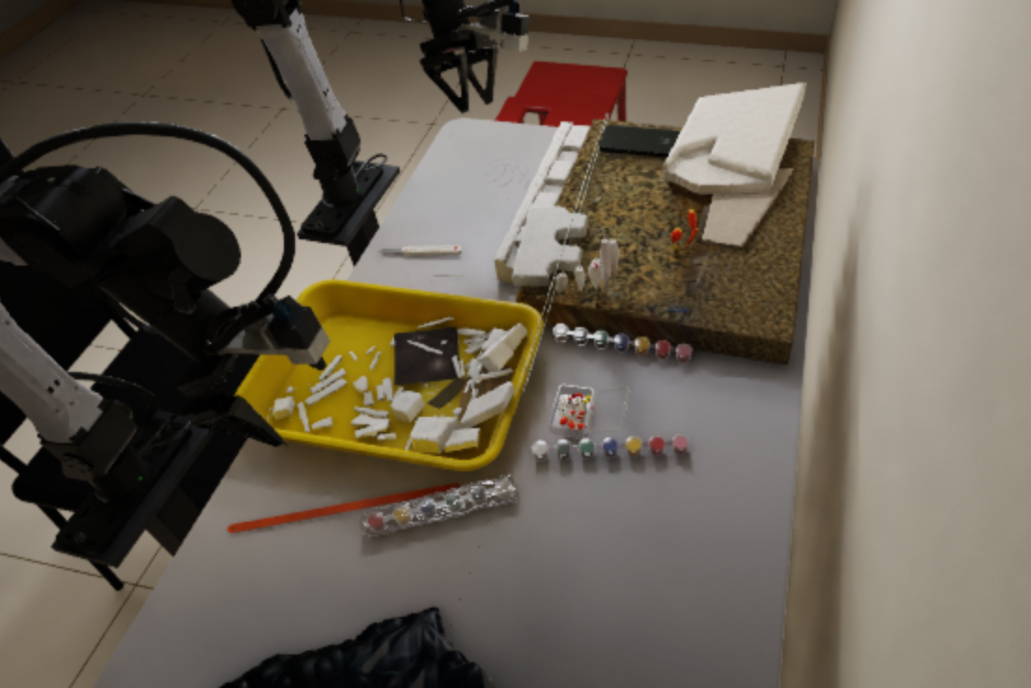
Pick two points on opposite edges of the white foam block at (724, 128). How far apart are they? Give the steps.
Physical span ≈ 18.8 cm
Opposite edges: (689, 115), (784, 150)
Apparent span = √((784 - 689)² + (150 - 115)²) = 101 px
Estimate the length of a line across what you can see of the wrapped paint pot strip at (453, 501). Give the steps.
Physical span ≈ 20.6 cm
Opposite edges: (359, 527), (518, 485)
Apparent span = √((518 - 359)² + (527 - 485)²) = 164 px
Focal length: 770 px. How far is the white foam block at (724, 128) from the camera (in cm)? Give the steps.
Distance = focal length · physical span / apparent span = 770 · 18.8 / 101 = 143.3 cm
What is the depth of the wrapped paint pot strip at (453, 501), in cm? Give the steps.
Distance = focal length · physical span / apparent span = 770 · 20.6 / 164 = 96.7 cm
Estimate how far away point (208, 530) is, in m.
1.001
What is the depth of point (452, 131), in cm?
156.9
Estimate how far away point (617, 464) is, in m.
1.040
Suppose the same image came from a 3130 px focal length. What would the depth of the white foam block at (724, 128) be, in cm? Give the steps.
Distance = focal length · physical span / apparent span = 3130 · 18.8 / 101 = 582.6 cm
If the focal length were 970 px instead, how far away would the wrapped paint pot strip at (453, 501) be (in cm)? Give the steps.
Distance = focal length · physical span / apparent span = 970 · 20.6 / 164 = 121.8 cm
